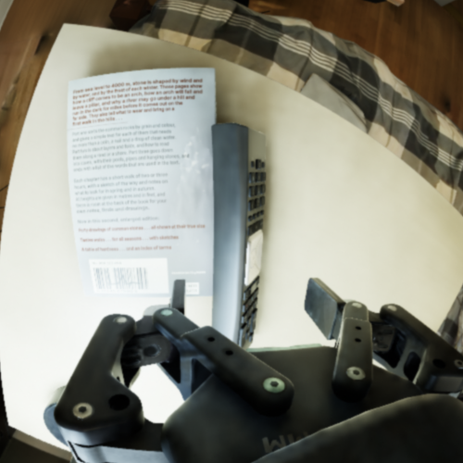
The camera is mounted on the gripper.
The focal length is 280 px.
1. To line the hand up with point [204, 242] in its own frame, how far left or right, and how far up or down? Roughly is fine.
0.02 m to the left and 0.02 m up
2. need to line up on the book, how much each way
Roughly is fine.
0.08 m to the left and 0.06 m up
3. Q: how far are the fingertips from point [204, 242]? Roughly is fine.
Around 0.05 m
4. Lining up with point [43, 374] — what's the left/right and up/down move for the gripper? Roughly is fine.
0.22 m to the left and 0.15 m down
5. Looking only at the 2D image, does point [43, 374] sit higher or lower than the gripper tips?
Lower
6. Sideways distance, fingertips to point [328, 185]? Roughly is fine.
0.09 m to the right
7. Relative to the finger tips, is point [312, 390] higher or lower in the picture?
Lower
